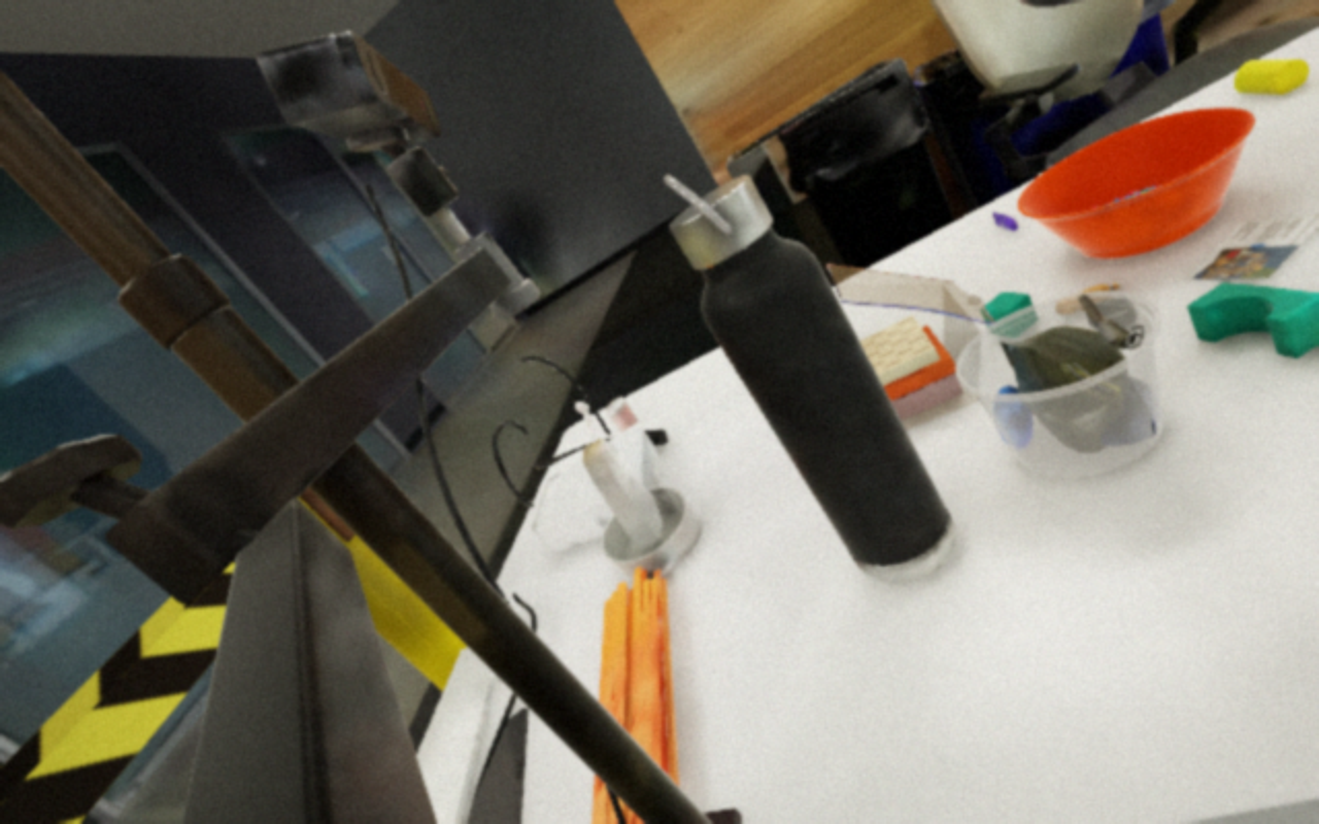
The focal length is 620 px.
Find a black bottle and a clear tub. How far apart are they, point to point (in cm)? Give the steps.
Black bottle: pixel (773, 287), depth ≈ 32.8 cm
Clear tub: pixel (1050, 429), depth ≈ 38.8 cm
Difference in the image plane ≈ 19.8 cm
Depth difference = 38.8 − 32.8 = 6.0 cm
Distance = √(difference in the image plane² + depth difference²) = √(19.8² + 6.0²) = 20.7 cm
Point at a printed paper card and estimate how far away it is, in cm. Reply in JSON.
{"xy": [1280, 239], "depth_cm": 47.3}
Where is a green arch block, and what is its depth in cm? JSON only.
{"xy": [1272, 318], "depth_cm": 38.2}
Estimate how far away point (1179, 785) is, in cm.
25.7
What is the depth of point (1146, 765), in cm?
26.8
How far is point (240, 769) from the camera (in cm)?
8.2
